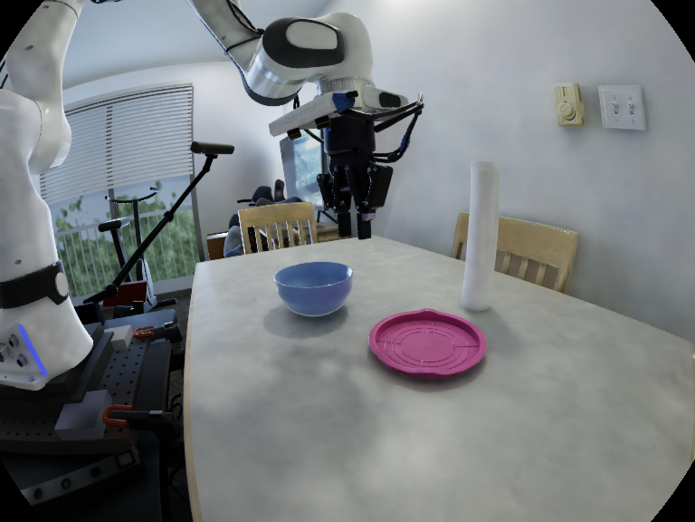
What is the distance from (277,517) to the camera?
5.84 inches

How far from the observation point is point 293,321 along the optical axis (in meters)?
0.487

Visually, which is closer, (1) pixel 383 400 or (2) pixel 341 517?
(2) pixel 341 517

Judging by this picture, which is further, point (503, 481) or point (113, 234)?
point (113, 234)

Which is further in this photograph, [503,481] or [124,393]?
[124,393]

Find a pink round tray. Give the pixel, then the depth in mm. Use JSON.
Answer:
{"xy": [432, 338], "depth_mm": 407}

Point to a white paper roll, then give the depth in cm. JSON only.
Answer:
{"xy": [488, 184], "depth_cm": 41.7}

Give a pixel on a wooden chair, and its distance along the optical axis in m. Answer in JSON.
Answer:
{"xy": [543, 249], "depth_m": 0.602}

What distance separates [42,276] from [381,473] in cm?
45.7

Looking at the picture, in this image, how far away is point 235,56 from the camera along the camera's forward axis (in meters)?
0.336

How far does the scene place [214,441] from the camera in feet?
0.727

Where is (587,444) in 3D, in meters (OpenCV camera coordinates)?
(0.250, 0.190, 0.161)

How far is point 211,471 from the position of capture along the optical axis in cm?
18.5

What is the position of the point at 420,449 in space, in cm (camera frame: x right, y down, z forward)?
(7.0, 18.2, 21.6)

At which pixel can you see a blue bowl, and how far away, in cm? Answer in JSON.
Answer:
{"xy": [333, 280], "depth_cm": 57.9}

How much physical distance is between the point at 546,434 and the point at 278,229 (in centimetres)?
144.3

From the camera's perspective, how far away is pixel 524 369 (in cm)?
30.5

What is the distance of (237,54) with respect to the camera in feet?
1.094

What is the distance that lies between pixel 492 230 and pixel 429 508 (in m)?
0.428

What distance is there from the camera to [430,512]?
14.9cm

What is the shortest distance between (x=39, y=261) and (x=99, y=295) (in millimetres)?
330
